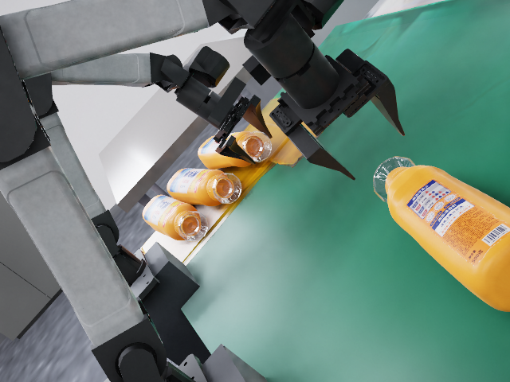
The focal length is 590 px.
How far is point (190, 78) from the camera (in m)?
1.154
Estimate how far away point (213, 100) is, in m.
1.154
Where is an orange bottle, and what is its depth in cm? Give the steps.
Position in the image: (479, 239)
Edges: (434, 259), (490, 196)
Size in pixels = sqrt((490 - 434)^2 + (259 - 196)^2) = 84 px
Physical size ≈ 8.4 cm
Distance from the camera = focal length * physical size / size in pixels = 590 * 8.4 / 84 = 59.0 cm
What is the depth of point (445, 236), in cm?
58.8
